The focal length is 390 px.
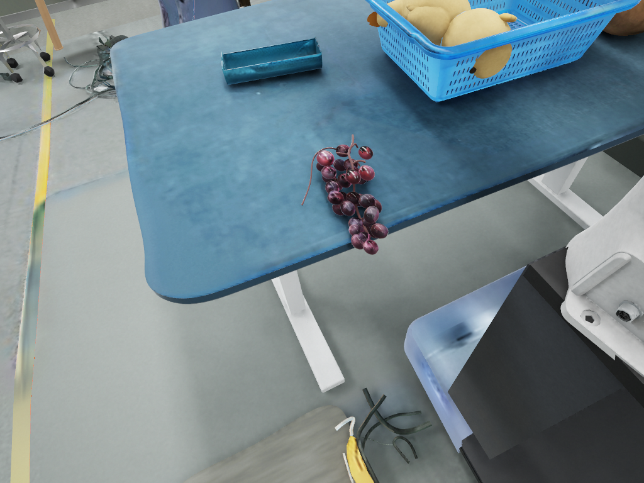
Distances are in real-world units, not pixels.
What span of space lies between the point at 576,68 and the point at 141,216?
2.349 feet

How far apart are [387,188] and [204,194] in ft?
0.819

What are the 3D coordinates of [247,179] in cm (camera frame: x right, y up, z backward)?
(-10.5, 8.7, -54.4)

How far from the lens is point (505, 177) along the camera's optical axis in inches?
19.99

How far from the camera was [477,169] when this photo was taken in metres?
0.519

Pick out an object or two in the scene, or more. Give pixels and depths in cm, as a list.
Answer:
- teal trough (233, 71): 65.4 cm

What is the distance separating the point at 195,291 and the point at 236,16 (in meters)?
0.697

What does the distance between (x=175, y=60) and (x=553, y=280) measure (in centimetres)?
75.4

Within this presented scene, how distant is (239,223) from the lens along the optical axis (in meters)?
0.496

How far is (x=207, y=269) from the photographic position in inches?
18.01

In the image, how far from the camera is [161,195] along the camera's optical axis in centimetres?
53.9

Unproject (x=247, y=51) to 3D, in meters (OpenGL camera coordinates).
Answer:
(-0.132, 0.338, -0.688)

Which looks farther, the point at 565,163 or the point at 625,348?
the point at 565,163

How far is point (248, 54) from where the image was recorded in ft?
2.271

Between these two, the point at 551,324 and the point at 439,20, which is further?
the point at 439,20

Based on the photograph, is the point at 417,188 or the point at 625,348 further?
the point at 417,188

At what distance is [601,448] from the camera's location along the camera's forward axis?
2.887 feet

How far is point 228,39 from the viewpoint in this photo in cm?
79.6
